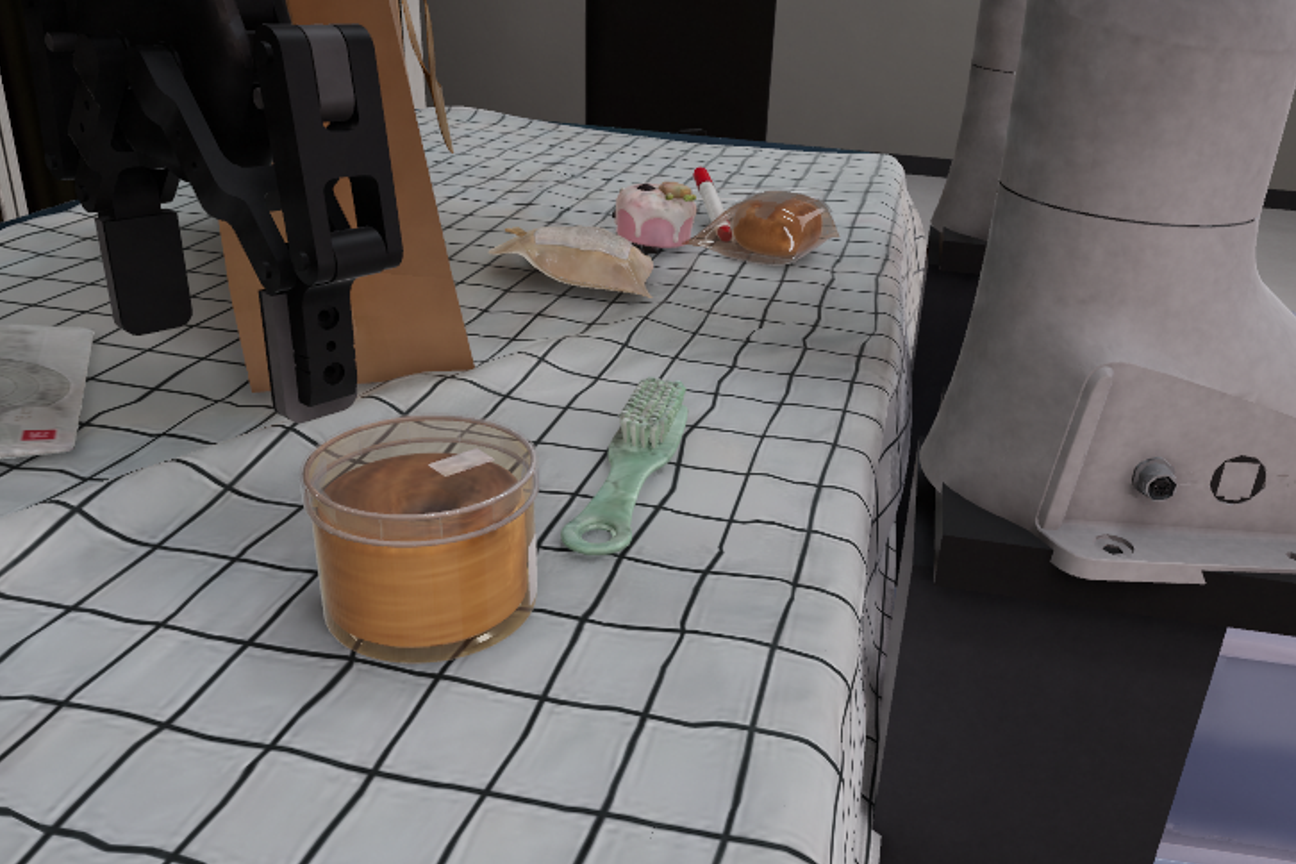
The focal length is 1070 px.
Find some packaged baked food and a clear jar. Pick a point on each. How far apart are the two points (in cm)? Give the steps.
Packaged baked food: at (772, 224), depth ≈ 86.6 cm
Clear jar: at (459, 620), depth ≈ 38.9 cm
Difference in the image plane ≈ 27.0 cm
Depth difference = 86.6 − 38.9 = 47.7 cm
Straight-line distance = √(difference in the image plane² + depth difference²) = √(27.0² + 47.7²) = 54.8 cm
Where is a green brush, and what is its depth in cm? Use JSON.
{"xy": [647, 407], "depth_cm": 56.4}
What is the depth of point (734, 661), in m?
0.403
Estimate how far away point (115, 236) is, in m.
0.329
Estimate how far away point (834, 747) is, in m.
0.380
